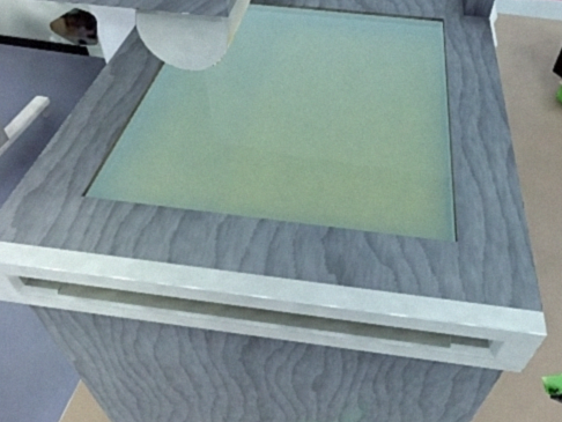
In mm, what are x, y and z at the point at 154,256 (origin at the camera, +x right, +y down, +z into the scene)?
(-29, 10, 128)

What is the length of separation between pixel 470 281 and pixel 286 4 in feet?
0.444

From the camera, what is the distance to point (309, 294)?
11.9cm

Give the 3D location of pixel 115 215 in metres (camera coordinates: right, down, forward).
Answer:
(-0.041, 0.001, 0.136)

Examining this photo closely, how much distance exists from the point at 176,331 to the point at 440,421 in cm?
8.8

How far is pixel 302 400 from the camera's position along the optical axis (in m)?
0.177

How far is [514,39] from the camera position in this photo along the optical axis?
2.369 feet

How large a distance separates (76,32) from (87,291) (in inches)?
71.56

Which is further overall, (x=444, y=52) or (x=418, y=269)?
(x=444, y=52)

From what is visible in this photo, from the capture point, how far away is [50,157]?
0.492ft

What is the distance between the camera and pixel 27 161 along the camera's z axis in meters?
1.882

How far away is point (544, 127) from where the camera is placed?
0.599 metres

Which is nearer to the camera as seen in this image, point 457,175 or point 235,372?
point 457,175

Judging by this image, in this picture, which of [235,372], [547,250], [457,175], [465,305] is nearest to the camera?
[465,305]

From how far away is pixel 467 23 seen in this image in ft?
0.631

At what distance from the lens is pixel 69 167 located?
0.484 ft

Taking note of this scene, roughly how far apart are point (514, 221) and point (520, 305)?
0.080 ft
